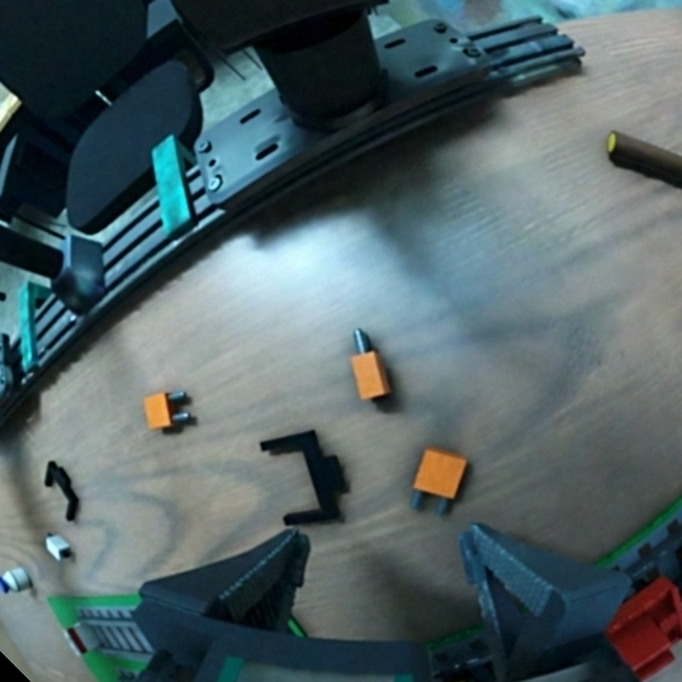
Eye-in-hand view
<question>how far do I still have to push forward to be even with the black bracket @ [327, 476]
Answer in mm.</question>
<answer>53</answer>
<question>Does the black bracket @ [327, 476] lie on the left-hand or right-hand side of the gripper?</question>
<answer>left</answer>
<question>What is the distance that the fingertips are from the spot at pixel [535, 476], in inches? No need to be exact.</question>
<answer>4</answer>
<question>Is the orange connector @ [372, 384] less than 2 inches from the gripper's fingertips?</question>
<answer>No</answer>
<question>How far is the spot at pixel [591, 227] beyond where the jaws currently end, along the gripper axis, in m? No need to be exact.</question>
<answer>0.07</answer>
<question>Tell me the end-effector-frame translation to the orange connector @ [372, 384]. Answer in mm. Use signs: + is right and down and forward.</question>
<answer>[-6, -59, 49]</answer>
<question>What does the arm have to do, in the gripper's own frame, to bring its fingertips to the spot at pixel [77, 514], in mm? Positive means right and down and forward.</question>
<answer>[-293, 104, 77]</answer>
